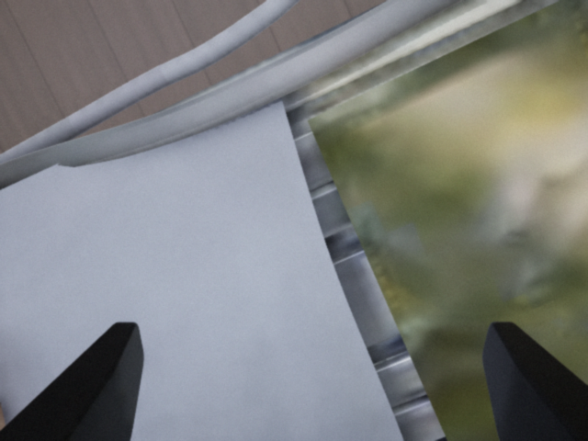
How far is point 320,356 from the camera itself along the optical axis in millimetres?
195

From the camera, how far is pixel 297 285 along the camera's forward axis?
7.55 inches

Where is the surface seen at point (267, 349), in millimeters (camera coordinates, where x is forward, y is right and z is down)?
(196, -9, 43)

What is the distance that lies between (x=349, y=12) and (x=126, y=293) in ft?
2.582

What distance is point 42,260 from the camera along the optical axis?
0.631 ft

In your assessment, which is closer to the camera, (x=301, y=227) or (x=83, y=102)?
(x=301, y=227)

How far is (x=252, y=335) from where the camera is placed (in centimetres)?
19.6

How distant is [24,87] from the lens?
3.091 feet

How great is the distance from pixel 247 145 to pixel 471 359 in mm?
102

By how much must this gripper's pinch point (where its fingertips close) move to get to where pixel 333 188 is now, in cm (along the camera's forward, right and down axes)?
(7.3, 0.9, -3.4)

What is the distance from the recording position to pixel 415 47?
17.9cm

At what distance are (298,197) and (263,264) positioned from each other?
0.025 meters

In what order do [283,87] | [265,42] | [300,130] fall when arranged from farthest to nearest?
[265,42]
[300,130]
[283,87]

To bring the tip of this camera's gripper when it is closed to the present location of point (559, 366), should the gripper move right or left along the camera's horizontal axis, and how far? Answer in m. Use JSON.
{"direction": "right", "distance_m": 0.040}

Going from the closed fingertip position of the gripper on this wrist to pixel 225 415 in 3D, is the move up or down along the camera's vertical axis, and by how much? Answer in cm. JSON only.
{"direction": "down", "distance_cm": 4.3}

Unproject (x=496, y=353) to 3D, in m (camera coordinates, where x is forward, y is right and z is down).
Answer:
(0.108, 0.037, 0.024)

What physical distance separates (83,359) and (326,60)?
11.0 cm

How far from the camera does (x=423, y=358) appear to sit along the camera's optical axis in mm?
195

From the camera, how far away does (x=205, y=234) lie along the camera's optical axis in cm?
19.0

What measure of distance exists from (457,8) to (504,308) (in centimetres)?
9.5

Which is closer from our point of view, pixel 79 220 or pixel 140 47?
pixel 79 220

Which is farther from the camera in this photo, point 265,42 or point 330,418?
point 265,42

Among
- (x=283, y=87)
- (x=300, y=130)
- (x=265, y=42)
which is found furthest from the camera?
(x=265, y=42)

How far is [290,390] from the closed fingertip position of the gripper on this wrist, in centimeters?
8.9

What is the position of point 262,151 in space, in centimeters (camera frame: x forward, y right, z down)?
(18.4, -1.0, -2.2)

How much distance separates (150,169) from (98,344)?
0.090 m

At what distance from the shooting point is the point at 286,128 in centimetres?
18.2
